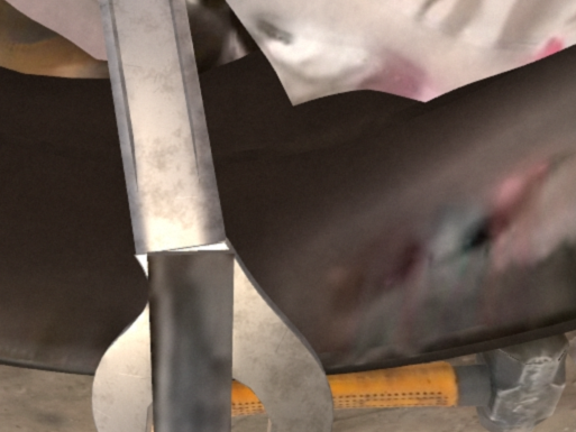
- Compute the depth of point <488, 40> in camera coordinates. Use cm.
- 16.0 centimetres
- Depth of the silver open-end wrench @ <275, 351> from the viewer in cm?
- 12.6 centimetres
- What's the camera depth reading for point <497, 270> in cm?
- 13.9 centimetres
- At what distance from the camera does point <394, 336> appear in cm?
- 13.8 centimetres
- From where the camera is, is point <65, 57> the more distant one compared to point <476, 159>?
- Yes
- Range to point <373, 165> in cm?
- 17.1 centimetres
